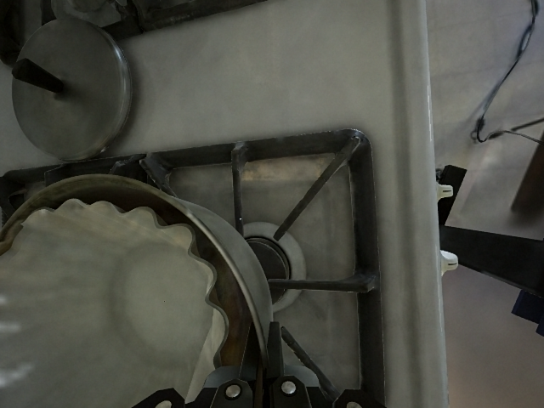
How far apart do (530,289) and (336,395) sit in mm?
544

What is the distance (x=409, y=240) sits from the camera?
178 mm

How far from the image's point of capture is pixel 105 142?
0.233 metres

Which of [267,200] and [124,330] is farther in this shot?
[267,200]

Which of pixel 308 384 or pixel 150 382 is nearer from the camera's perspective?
pixel 308 384

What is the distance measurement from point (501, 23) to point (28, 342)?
1.681m

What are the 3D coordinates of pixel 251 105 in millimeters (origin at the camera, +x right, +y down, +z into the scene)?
(-21, -100, 215)

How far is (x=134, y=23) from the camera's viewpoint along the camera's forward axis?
0.775 ft

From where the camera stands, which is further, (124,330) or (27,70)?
(27,70)

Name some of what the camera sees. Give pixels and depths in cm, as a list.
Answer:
- burner grate [348,142]: 16.6 cm
- silver lid [59,74]: 22.9 cm

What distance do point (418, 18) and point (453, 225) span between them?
1.097 m

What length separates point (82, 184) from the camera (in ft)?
0.334

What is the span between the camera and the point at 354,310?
0.665 ft

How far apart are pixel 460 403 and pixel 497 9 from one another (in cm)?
178.2

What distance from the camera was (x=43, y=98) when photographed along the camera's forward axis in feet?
0.768

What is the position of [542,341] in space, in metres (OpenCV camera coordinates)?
(1.155, 0.586, 0.899)

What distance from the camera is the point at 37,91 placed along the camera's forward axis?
235 mm

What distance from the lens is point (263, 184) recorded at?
24.0 centimetres
